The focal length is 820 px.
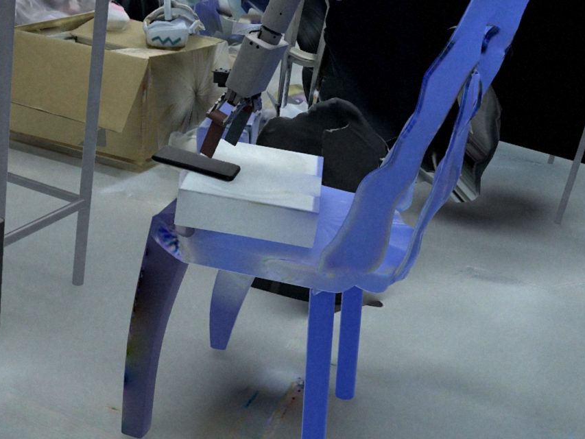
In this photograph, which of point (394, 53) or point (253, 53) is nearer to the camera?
point (253, 53)

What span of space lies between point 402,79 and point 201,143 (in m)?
0.677

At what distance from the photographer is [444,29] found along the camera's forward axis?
6.530ft

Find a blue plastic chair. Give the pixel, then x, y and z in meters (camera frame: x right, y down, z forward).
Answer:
(343, 250), at (0.073, 0.044, 1.173)

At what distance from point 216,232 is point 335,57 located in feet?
3.053

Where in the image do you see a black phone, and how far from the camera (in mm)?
(170, 156), 1286 mm

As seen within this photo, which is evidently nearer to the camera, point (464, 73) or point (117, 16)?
point (464, 73)

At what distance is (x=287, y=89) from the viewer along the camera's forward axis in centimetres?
211.5

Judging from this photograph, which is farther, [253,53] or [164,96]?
[164,96]

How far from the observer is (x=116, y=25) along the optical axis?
2.933 m

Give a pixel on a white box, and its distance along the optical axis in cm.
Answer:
[267,212], 119.9 cm

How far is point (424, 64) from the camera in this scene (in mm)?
2067

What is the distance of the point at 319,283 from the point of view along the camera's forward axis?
1185 mm

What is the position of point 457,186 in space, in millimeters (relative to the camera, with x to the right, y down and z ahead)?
(409, -82, 2041)

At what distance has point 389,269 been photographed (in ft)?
4.144

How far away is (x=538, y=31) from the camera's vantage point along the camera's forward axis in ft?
8.710

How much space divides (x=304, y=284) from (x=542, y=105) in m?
1.796

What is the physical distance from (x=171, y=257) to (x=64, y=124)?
5.061 ft

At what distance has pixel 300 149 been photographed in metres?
2.020

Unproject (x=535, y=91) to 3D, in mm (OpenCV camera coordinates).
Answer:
(800, -420, 2717)
